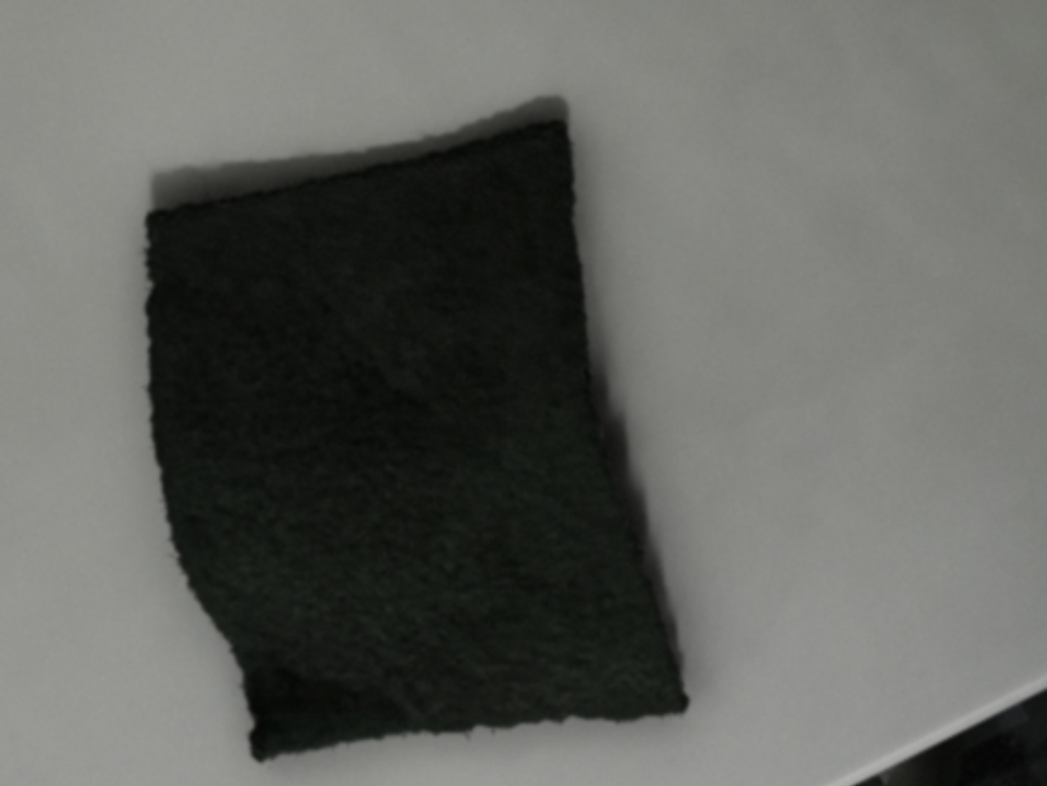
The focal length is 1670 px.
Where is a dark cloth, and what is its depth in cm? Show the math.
Pixel: (340, 374)
Endpoints: (335, 172), (452, 732)
Size in pixels = √((452 - 335)² + (732 - 172)²) = 572 px
True size ≈ 14.3 cm
Distance = focal length · true size / size in pixels = 1670 · 14.3 / 572 = 41.8 cm
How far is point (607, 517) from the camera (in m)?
0.380
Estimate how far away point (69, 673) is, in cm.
45.1
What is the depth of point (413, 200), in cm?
41.6
